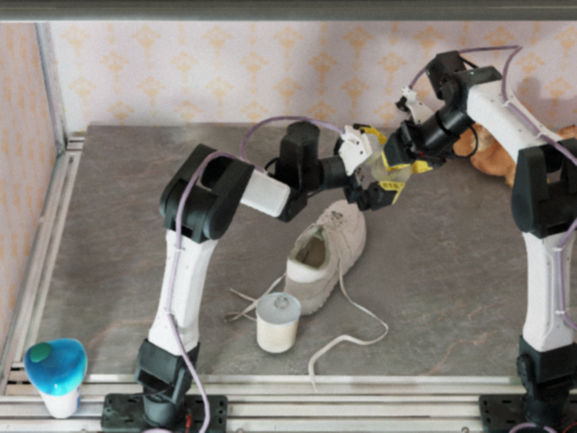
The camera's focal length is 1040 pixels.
Input: Compared with pixel (122, 172), is the cylindrical container at (283, 324) closer to the camera?
Output: Yep.
Input: For my depth test, please say which of pixel (279, 65) and the lace at (247, 309) is the farther object. Reply in plain English.
Output: Pixel (279, 65) sits farther back.
Input: what is distance of pixel (117, 218) to the camera
[cm] Reply in plain English.
Output: Looks like 203 cm.
Input: distance the cylindrical container at (283, 324) and the lace at (247, 309)
[cm] Reply in plain English.
Output: approx 14 cm
